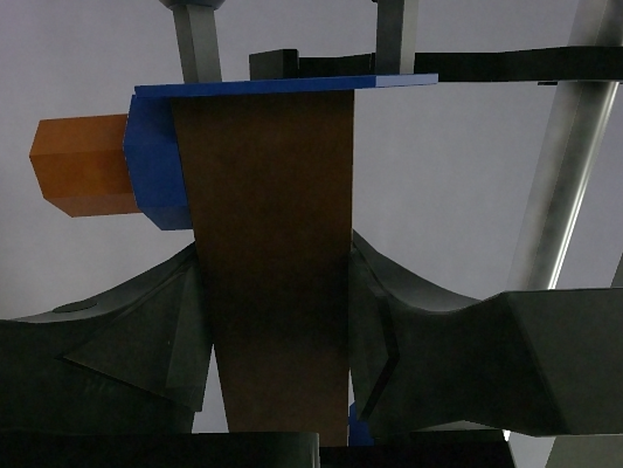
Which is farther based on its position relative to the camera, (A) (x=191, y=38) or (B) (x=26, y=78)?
(B) (x=26, y=78)

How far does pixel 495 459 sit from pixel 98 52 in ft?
1.61

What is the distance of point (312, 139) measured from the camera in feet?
0.32

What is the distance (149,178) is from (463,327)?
9.2cm

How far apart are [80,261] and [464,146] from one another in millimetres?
544

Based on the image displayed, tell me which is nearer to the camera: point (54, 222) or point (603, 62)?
point (603, 62)

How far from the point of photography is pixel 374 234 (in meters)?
0.49

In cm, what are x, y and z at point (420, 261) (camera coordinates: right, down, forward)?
(15.9, 4.0, 51.5)

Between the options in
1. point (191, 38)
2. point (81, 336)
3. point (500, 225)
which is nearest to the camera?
point (81, 336)

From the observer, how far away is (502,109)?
0.45 meters

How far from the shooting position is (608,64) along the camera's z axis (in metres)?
0.11

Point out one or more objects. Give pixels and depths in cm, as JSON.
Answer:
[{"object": "long black hook", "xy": [489, 66], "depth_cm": 13.1}, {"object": "long brown beam", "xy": [246, 220], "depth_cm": 10.7}]

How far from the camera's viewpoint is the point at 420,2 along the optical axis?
1.303 feet

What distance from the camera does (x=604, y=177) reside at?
0.49 m

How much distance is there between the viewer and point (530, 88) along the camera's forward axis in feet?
1.44

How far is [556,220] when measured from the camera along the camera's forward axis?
146mm

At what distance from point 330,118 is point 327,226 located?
0.03 meters

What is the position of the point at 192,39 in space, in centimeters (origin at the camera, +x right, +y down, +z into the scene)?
(-3.5, -5.8, 10.2)
